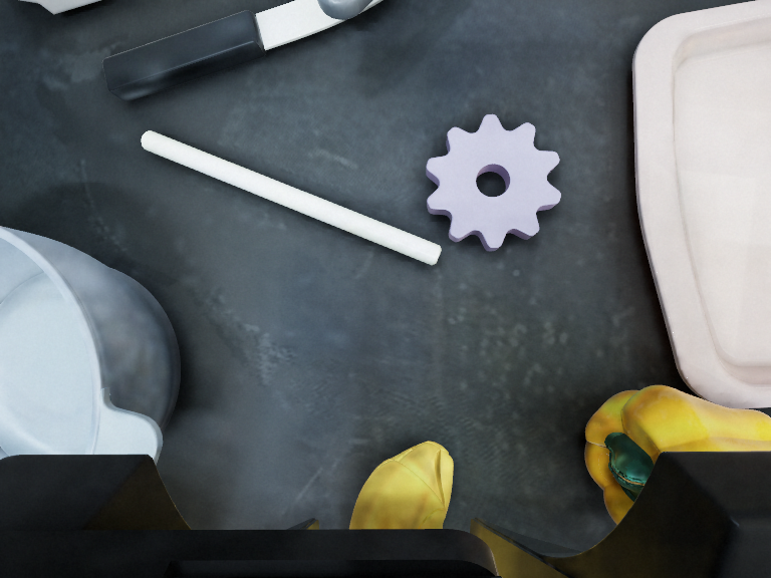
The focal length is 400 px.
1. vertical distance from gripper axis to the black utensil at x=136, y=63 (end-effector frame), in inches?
6.5 inches up
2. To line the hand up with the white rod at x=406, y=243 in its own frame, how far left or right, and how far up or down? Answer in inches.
0.2 inches right, 3.7 inches up
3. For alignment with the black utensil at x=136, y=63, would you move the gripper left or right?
Left
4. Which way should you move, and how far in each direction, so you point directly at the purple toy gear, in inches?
1.4 inches right, 5.0 inches up
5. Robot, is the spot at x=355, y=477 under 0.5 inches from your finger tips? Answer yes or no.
No
